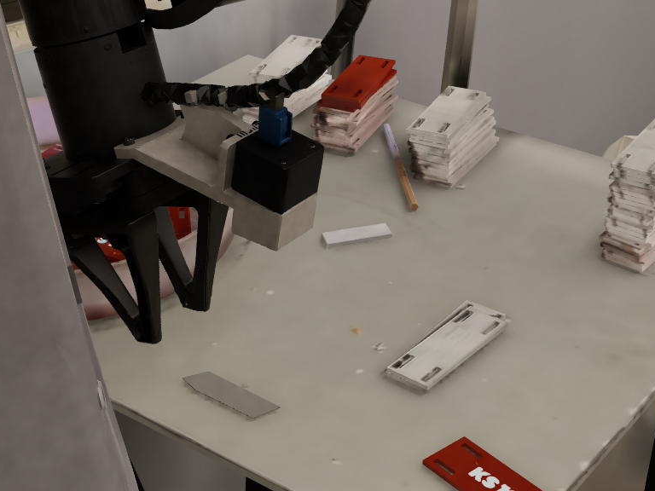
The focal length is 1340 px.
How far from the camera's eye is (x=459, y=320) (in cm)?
74.3

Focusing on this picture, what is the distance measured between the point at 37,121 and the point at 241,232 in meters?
0.368

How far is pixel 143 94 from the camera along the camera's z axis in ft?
2.046

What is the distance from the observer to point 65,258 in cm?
27.1

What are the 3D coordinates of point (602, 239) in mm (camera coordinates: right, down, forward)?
(165, -3, 801)

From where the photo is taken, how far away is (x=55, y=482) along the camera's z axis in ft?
0.897

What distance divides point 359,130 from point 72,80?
0.346 m

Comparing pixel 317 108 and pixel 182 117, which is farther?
pixel 317 108

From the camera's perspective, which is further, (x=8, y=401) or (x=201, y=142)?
(x=201, y=142)

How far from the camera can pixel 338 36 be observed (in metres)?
0.568

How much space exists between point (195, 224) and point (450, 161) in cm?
17.6

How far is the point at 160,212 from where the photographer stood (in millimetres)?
699

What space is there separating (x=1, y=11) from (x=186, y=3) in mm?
375

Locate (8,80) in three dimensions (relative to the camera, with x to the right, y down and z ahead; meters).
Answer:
(-0.057, -0.030, 0.241)

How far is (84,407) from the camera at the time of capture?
27.2 centimetres

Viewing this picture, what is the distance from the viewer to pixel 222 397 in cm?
69.0

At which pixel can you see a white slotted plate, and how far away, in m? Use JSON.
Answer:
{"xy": [456, 337], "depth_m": 0.728}

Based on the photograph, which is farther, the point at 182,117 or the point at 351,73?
the point at 351,73
